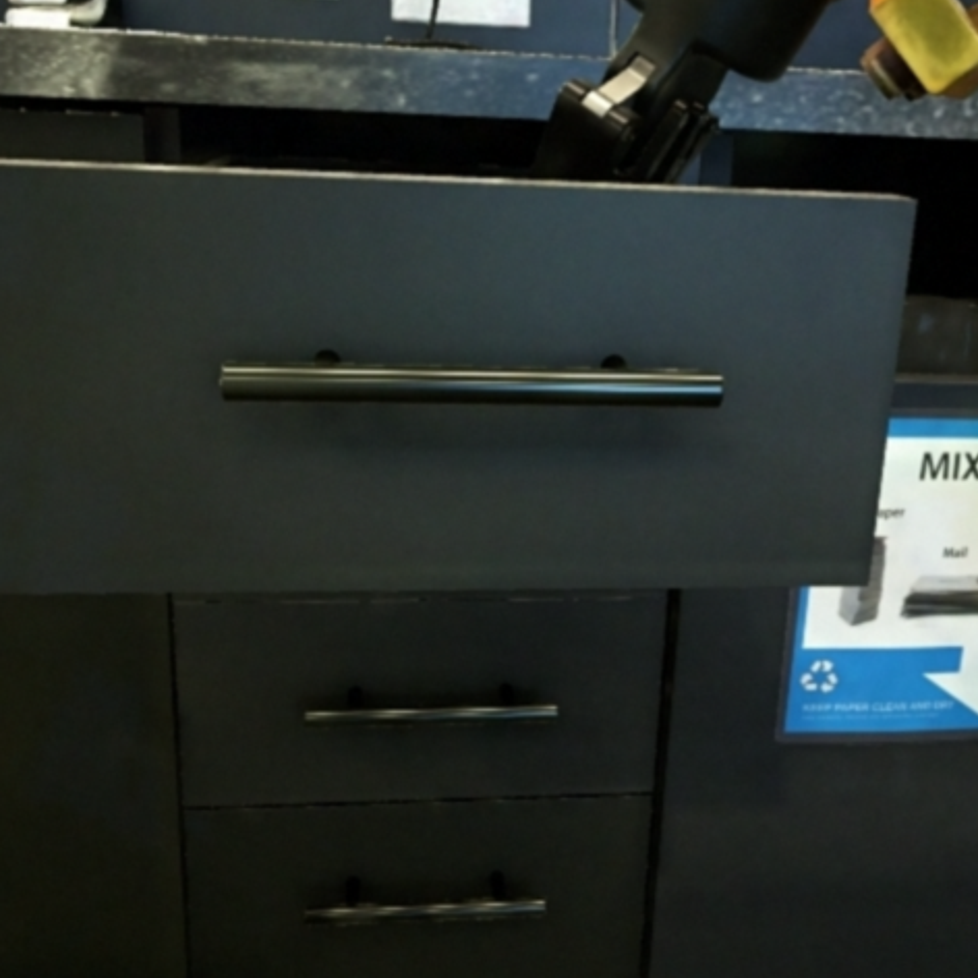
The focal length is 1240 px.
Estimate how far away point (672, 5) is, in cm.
44.3
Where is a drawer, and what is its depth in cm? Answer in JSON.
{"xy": [535, 720], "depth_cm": 76.2}
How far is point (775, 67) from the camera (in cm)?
46.2
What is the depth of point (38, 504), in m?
0.407
